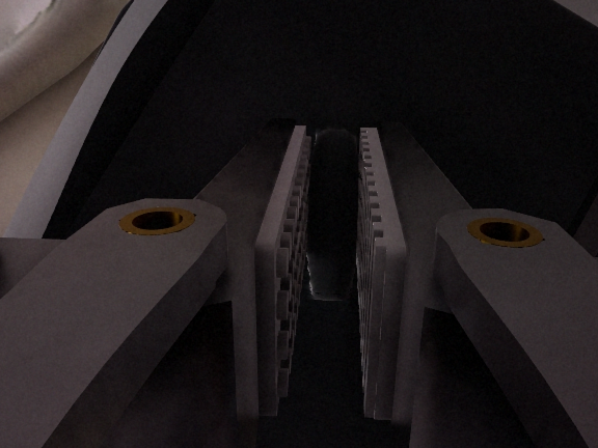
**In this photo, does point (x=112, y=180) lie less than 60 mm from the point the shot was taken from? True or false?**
false

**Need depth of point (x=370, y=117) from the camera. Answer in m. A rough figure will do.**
0.12 m

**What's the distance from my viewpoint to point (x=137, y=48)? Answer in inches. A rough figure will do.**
5 in

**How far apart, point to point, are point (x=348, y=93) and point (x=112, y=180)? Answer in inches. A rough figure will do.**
2 in

